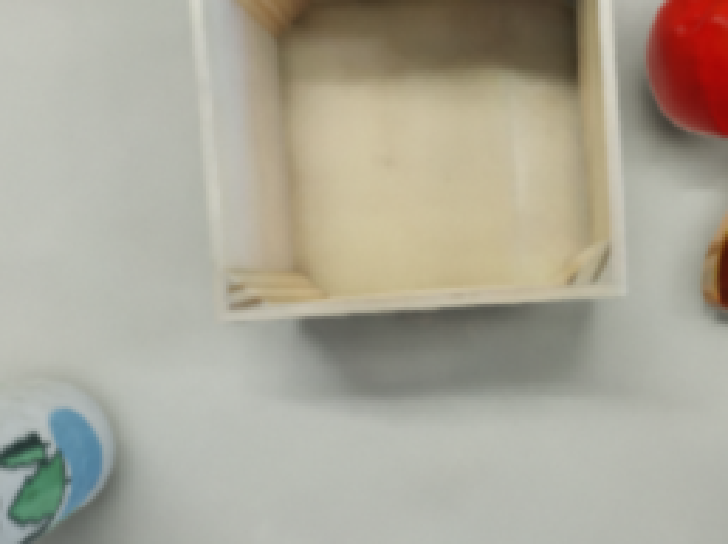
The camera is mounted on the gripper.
<question>What's the z-distance of the wooden open box near x=495, y=170 from the camera? (in centimetres) Leave out the unit.</question>
<answer>23.4</answer>
<question>Give me the direct distance from the surface at x=684, y=153 to the wooden open box near x=495, y=170. (in centimetres) Leave out the unit.</question>
<answer>7.9</answer>
<question>Tell me the distance between the camera and the surface at x=684, y=153. (in centimetres) Leave out the unit.</question>
<answer>21.6</answer>
<question>Give me the direct distance from the surface at x=551, y=187 to the surface at x=656, y=255. (in centimetres) Leave out the unit.</question>
<answer>5.2</answer>
<question>Give me the range from the camera to the surface at x=498, y=505. (in centimetres) Leave out the unit.</question>
<answer>23.7</answer>
